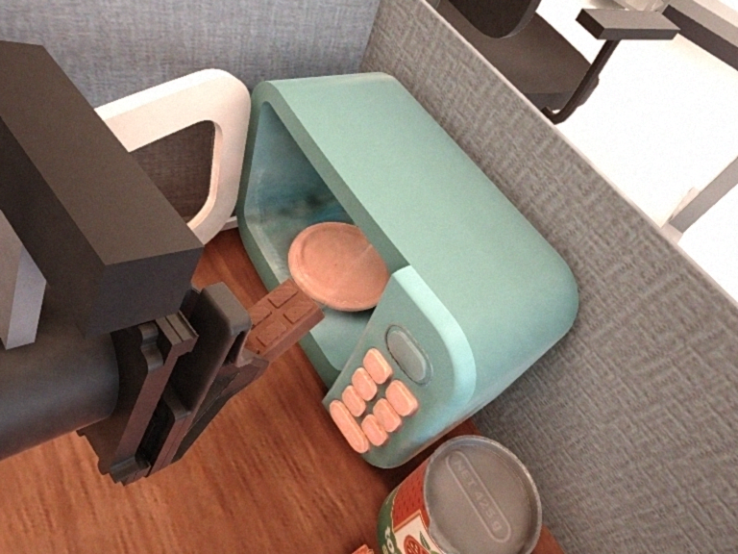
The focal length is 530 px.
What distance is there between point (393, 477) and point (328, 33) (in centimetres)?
30.1

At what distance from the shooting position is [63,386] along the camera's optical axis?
0.571 ft

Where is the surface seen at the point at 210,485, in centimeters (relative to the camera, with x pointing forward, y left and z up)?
(31.5, 9.3, -12.3)

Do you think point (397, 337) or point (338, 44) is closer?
point (397, 337)

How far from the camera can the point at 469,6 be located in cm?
117.2

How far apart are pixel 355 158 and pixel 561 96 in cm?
117.9

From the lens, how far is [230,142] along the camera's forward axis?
0.35 metres

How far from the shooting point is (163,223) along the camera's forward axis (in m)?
0.13

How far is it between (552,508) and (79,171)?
35.4cm

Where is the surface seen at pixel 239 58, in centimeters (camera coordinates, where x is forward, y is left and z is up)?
(35.6, 8.6, 14.6)

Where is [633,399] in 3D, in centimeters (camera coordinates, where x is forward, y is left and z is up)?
(28.6, -14.2, -6.6)

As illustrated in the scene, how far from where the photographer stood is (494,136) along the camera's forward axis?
31.1cm

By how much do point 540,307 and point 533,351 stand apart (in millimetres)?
25

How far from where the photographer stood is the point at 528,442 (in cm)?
36.3

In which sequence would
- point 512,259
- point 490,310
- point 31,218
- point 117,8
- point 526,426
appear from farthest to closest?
point 526,426 > point 117,8 > point 512,259 > point 490,310 > point 31,218

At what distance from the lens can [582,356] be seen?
0.30 meters

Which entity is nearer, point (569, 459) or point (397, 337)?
point (397, 337)

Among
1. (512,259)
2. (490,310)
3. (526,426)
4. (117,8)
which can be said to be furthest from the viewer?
(526,426)

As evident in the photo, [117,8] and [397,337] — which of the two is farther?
[117,8]

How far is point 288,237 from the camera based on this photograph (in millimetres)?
413

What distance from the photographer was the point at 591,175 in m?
0.27

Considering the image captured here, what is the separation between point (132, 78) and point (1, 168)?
0.24 meters

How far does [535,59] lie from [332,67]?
3.768 ft
